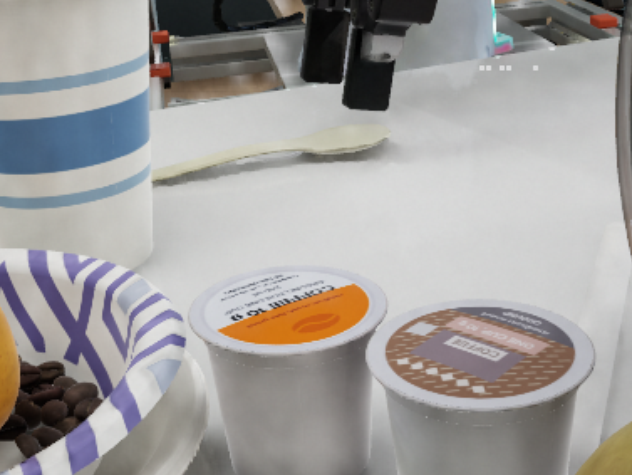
- From the camera, how far is the pale spoon seen at column 361, row 138?
- It's about 53.7 cm away.
- What's the distance to point column 215, row 437 from the camera position?
- It's roughly 29.6 cm from the lens.
- What depth would a depth sensor at the camera report for the upright paper cup seen at column 61, row 91?
- It's 36.1 cm away.
- What distance is the coffee pod seen at column 285, row 361 from the camera at?
- Close to 24.6 cm.
- Give me the depth of point column 326, row 383.
- It's 25.2 cm away.
